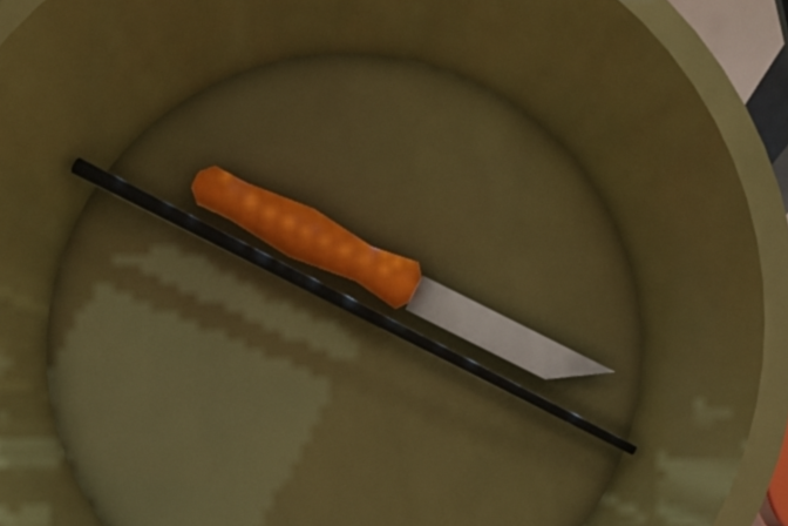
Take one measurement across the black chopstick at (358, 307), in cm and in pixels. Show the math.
Actual span ≈ 26.1 cm
Edges: (73, 164), (636, 447)
Apparent span = sqrt((636 - 73)^2 + (447 - 164)^2) = 630 px
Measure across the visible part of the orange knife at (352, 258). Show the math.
Actual span ≈ 18.3 cm
Edges: (194, 179), (584, 374)
Apparent span = sqrt((584 - 194)^2 + (374 - 179)^2) = 436 px
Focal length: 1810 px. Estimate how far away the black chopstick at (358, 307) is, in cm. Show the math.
Distance from the camera = focal length * actual span / apparent span = 1810 * 26.1 / 630 = 75.0 cm
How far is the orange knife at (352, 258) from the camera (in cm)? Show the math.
Distance from the camera = focal length * actual span / apparent span = 1810 * 18.3 / 436 = 76.0 cm
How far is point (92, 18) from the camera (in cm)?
71.0
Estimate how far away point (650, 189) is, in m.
0.744
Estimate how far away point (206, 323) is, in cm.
77.1
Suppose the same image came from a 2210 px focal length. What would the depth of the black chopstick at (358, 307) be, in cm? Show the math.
Distance from the camera = focal length * actual span / apparent span = 2210 * 26.1 / 630 = 91.6 cm
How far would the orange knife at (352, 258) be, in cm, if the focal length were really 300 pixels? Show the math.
Distance from the camera = focal length * actual span / apparent span = 300 * 18.3 / 436 = 12.6 cm
